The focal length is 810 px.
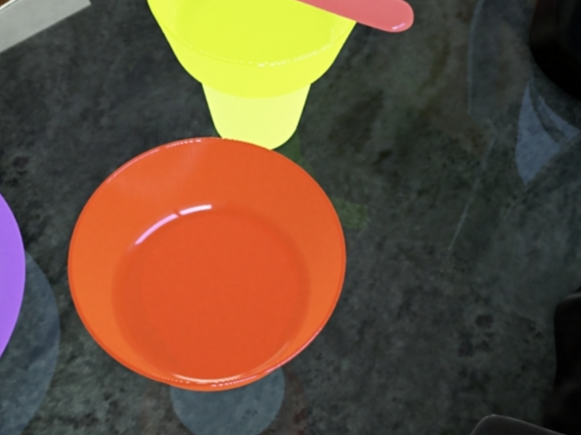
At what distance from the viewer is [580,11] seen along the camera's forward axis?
569 millimetres

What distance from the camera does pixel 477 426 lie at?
0.409 meters

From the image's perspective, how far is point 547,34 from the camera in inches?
22.40

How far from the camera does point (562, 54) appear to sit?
55.6 centimetres

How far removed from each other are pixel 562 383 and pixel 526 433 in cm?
10.4

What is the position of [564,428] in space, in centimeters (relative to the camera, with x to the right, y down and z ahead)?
(14.6, 11.3, 43.8)

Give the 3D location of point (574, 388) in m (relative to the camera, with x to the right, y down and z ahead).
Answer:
(0.155, 0.094, 0.449)

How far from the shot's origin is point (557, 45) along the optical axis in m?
0.559

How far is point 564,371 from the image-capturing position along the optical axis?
468mm

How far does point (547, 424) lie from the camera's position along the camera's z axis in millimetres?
452

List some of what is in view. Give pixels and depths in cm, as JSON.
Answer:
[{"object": "orange bowl", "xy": [226, 215], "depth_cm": 41.0}]

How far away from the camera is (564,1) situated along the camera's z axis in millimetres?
573
